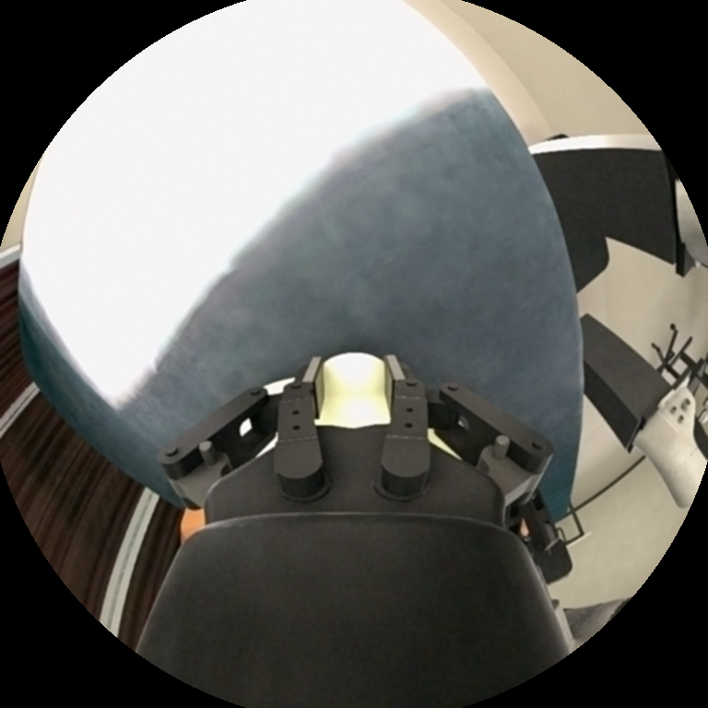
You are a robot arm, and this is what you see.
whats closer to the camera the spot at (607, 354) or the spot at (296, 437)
The spot at (296, 437).
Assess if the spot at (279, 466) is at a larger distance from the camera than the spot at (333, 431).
No.
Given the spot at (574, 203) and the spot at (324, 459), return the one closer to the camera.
The spot at (324, 459).
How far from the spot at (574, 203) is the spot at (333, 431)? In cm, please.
About 48 centimetres.
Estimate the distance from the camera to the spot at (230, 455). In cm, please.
About 9 centimetres.
